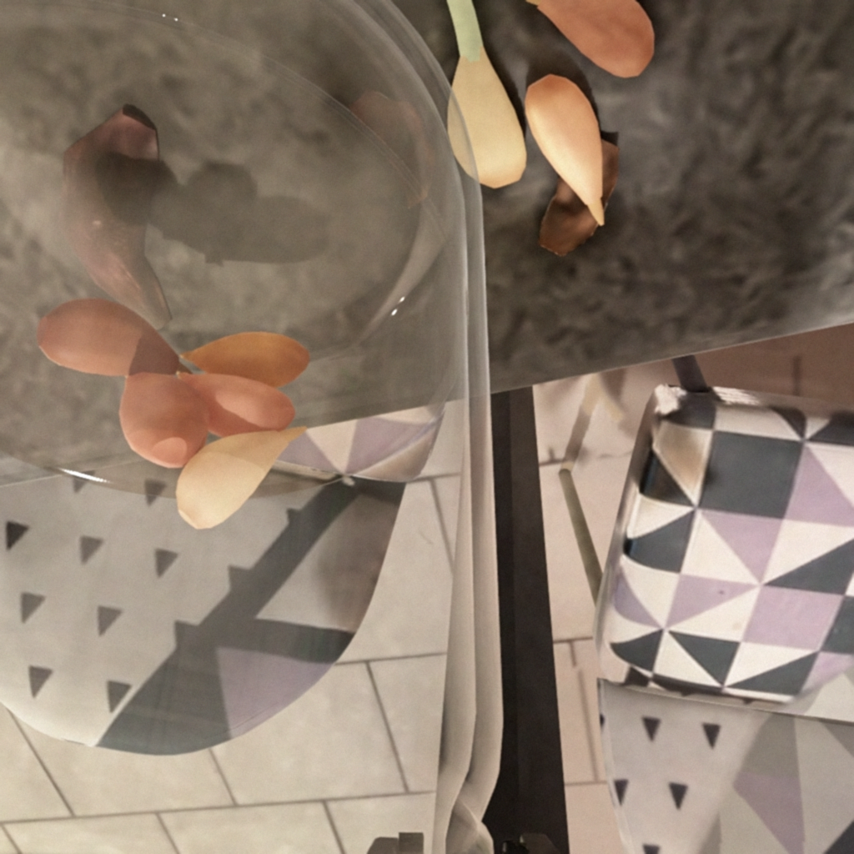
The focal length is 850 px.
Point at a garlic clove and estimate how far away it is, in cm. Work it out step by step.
Location: (554, 101)
Endpoints: (539, 79), (602, 193)
Size in the image = sqrt((602 - 539)^2 + (193 - 79)^2) = 130 px
Physical size: about 2.6 cm
Depth = focal length * physical size / size in the image = 850 * 2.6 / 130 = 17.0 cm
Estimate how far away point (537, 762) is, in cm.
50.0
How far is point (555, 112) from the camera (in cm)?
16.5
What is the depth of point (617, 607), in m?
0.646
